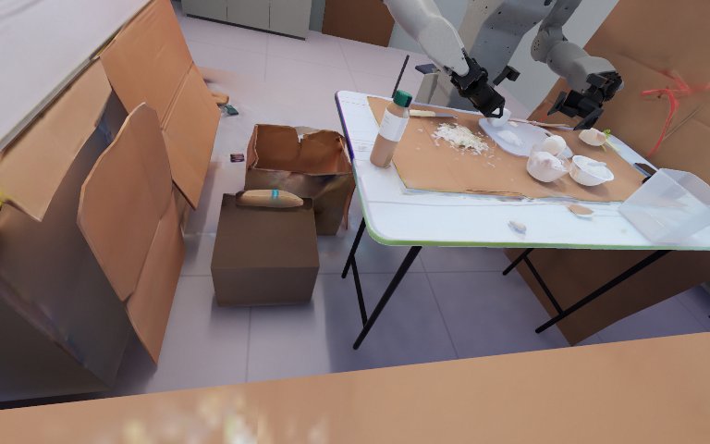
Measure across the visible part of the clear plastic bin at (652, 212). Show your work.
True size ≈ 20.3 cm
Edges: (642, 235), (702, 180)
Apparent size = √((702 - 642)² + (235 - 180)²) = 81 px
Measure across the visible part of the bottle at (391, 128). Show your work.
True size ≈ 14.2 cm
Edges: (377, 167), (400, 106)
Apparent size = √((400 - 377)² + (167 - 106)²) = 65 px
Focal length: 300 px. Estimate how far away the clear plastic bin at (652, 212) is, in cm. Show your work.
Distance = focal length · true size / apparent size = 300 · 20.3 / 81 = 75.2 cm
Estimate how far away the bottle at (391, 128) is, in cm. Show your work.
Distance = focal length · true size / apparent size = 300 · 14.2 / 65 = 65.5 cm
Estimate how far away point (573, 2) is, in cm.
114.4
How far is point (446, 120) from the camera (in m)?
0.956
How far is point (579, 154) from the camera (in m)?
1.029
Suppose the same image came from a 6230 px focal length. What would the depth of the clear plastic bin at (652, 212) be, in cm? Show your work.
Distance = focal length · true size / apparent size = 6230 · 20.3 / 81 = 1561.3 cm
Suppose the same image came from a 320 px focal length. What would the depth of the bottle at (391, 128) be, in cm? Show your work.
Distance = focal length · true size / apparent size = 320 · 14.2 / 65 = 69.9 cm
